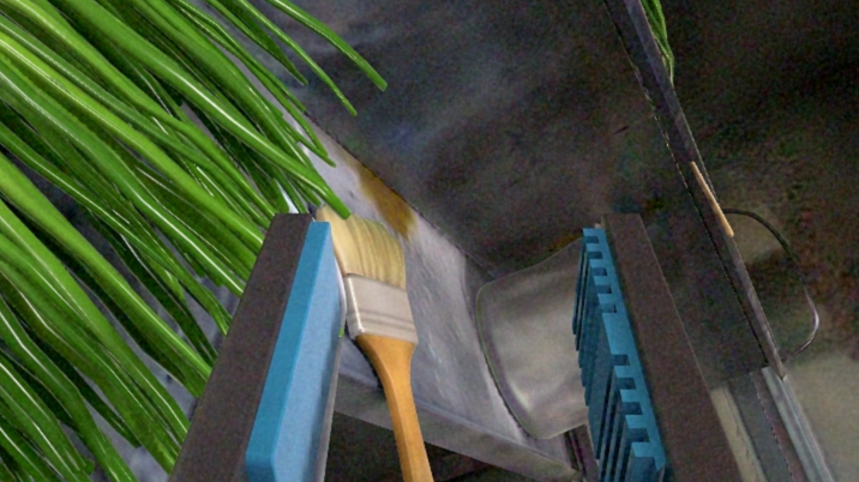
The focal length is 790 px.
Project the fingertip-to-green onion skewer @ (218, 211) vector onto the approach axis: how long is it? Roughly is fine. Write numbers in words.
Five centimetres
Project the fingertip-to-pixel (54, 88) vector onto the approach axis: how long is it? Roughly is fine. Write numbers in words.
Six centimetres
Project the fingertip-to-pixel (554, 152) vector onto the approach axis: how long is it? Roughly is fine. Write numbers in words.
Thirty-five centimetres
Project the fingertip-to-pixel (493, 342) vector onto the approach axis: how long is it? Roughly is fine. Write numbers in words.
Thirty centimetres
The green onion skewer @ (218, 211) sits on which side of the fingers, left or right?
Left
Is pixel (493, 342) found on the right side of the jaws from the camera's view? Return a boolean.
True
